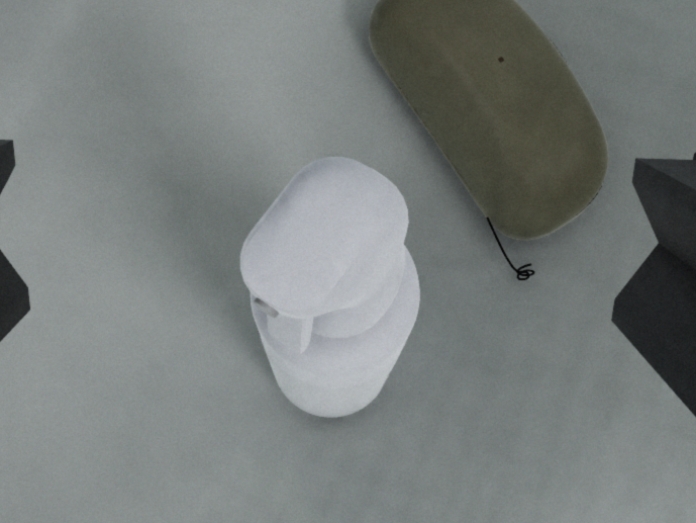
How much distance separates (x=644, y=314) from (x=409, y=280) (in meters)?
0.188

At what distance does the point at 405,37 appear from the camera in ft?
1.406

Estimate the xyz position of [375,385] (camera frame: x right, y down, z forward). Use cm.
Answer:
(1.2, 5.4, 34.5)

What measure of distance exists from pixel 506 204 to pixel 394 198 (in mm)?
217

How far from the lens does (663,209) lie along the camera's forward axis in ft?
0.293

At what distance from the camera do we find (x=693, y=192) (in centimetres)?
8.0

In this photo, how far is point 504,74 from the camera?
40.8 centimetres

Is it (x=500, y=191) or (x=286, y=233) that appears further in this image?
(x=500, y=191)

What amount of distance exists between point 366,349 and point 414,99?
0.695 ft

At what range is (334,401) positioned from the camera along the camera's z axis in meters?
0.347

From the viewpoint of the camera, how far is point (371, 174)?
21.1 cm

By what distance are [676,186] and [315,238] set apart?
0.399ft

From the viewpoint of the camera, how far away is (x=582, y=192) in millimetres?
415

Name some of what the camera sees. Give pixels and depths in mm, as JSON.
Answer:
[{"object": "glasses case", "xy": [540, 183], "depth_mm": 406}]

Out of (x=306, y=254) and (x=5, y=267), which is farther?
(x=306, y=254)

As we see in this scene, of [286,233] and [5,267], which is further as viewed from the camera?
[286,233]

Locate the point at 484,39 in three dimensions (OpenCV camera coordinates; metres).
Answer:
(0.071, -0.114, 0.414)

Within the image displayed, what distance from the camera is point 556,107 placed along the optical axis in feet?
1.332
